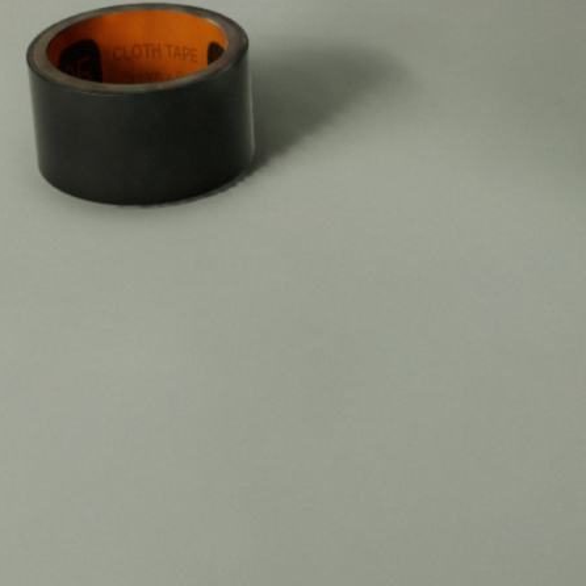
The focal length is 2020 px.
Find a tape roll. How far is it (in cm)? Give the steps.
Position in the image: (160, 107)
Edges: (31, 112), (250, 96)
Size in the image = sqrt((250 - 31)^2 + (112 - 96)^2) = 220 px
Actual size: about 4.5 cm
Depth = focal length * actual size / size in the image = 2020 * 4.5 / 220 = 41.3 cm
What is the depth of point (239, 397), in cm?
34.4
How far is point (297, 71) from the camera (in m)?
0.459
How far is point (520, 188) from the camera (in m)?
0.404
